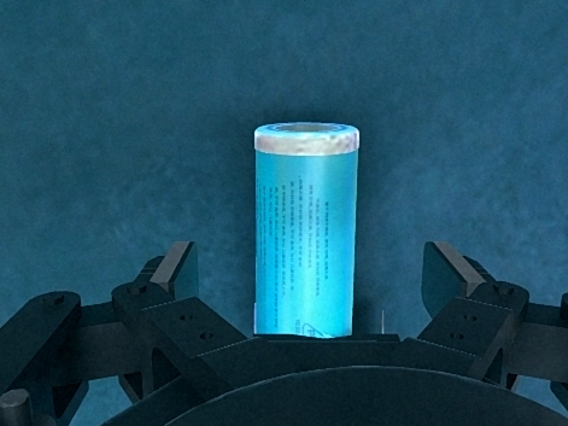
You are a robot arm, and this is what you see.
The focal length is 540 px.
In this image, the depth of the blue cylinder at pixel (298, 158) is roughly 21.4cm.
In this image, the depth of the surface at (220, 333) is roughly 10.2cm.
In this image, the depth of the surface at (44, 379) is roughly 10.9cm.
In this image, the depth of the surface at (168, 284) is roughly 14.2cm.
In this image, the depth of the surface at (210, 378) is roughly 8.7cm.
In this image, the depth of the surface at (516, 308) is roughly 12.5cm.
